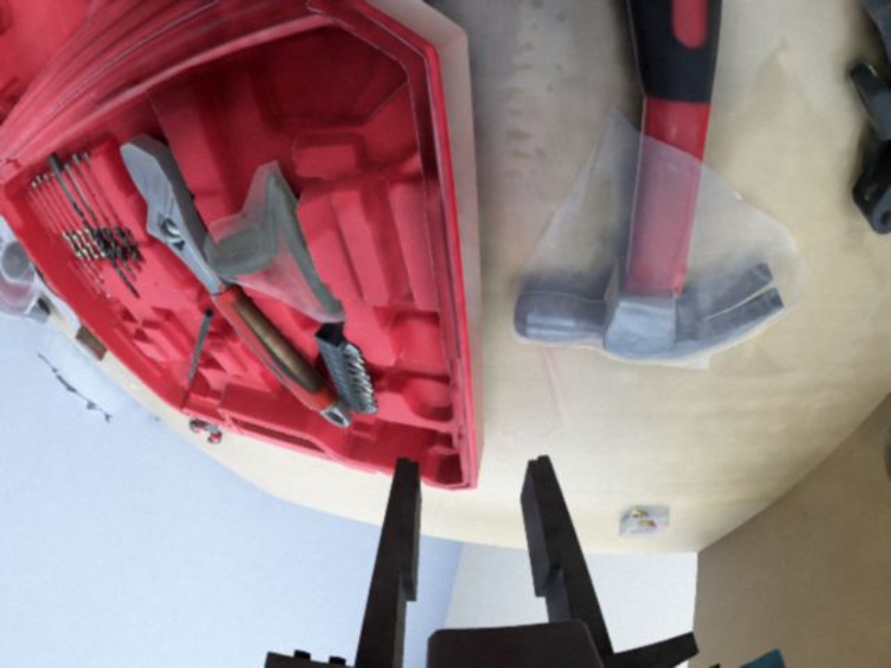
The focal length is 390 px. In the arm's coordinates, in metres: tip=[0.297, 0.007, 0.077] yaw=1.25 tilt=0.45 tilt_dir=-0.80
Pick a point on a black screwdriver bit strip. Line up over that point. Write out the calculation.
Black screwdriver bit strip: at (351, 393)
Going straight down, the gripper lands at: (503, 317)
Gap right in the image ~ -0.072 m
Gap up in the image ~ -0.049 m
Image right, in the arm's axes = (cos(yaw), sin(yaw)) = (cos(1.25), sin(1.25)) = (0.315, 0.949)
Image up, in the arm's axes = (-sin(yaw), cos(yaw)) = (-0.949, 0.315)
Move = gap right * image right + gap up * image up = -0.072 * (0.315, 0.949) + (-0.049) * (-0.949, 0.315) = (0.024, -0.084) m
New position = tip + move = (0.297, 0.007) + (0.024, -0.084) = (0.321, -0.077) m
Length of the move = sqrt(0.024**2 + (-0.084)**2) = 0.087 m
Lined up to begin with (within 0.02 m)? 0.087 >= 0.02, so no
